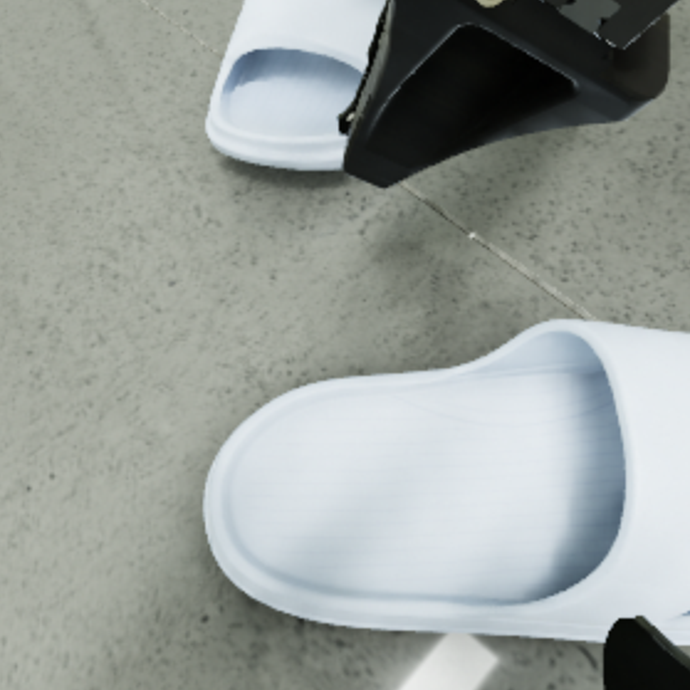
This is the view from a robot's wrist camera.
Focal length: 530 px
**Question:** camera distance: the spot at (x=102, y=446) less than the spot at (x=189, y=656)?
(A) No (B) Yes
**Answer:** A

**Question:** Depth estimate for the spot at (x=354, y=458), please.
(A) 18.3 cm (B) 62.3 cm (C) 33.7 cm (D) 9.9 cm
**Answer:** A

**Question:** closer to camera: the spot at (x=374, y=401) or the spot at (x=102, y=312)?
(A) the spot at (x=102, y=312) (B) the spot at (x=374, y=401)
**Answer:** B

**Question:** From where this photo was taken, how far away is the spot at (x=28, y=671)?
(A) 16.4 cm (B) 29.0 cm
**Answer:** A

**Question:** What depth does the camera see the spot at (x=458, y=315) at?
(A) 107.3 cm (B) 49.5 cm (C) 10.5 cm (D) 22.8 cm
**Answer:** D

